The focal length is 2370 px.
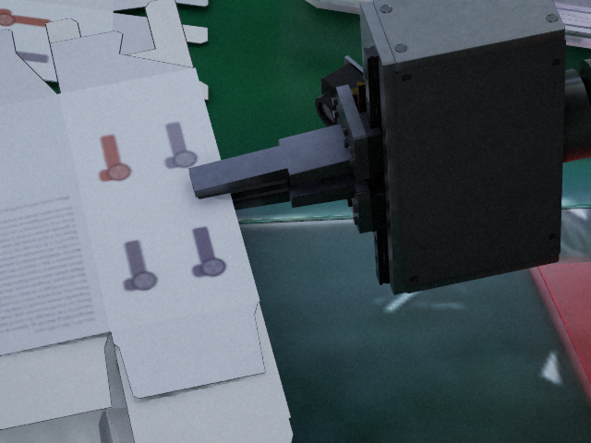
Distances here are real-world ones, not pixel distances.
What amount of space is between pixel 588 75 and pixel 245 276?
19.4cm

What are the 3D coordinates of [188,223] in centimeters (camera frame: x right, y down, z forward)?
(-4.8, 0.1, 106.7)

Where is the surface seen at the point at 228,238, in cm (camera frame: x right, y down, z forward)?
(-3.0, 0.8, 105.9)

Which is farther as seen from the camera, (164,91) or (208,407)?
(164,91)

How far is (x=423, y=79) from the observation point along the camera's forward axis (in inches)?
40.71

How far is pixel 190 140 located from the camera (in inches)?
43.44

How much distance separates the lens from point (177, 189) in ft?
3.550

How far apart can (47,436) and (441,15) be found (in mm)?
252

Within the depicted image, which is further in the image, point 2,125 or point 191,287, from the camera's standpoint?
point 2,125

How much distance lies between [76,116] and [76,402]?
0.568 feet

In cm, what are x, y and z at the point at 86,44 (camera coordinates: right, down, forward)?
(-10.2, -8.6, 115.4)

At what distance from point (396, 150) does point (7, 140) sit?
0.615 ft

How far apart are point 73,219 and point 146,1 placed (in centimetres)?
30.5

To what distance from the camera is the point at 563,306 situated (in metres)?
1.228

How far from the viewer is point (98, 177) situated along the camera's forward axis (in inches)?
42.93

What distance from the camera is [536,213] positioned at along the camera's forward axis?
111.2cm

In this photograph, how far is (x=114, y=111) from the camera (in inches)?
44.11

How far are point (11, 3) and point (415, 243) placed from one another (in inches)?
13.16

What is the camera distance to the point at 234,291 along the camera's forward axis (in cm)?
103.7

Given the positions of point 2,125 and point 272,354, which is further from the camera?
point 2,125

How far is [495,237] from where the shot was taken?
1118 mm
